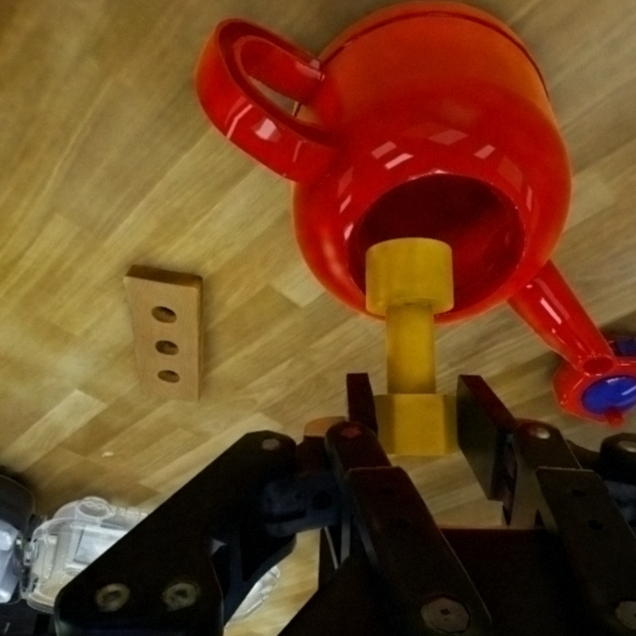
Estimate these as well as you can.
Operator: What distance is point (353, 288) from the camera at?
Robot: 19 centimeters
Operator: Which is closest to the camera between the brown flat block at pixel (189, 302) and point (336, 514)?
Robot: Point (336, 514)
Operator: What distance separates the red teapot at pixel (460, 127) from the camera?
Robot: 15 centimeters
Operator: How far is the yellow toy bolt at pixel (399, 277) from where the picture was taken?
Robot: 16 centimeters
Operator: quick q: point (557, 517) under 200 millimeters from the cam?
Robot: Yes
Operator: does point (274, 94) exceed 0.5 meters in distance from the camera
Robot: No
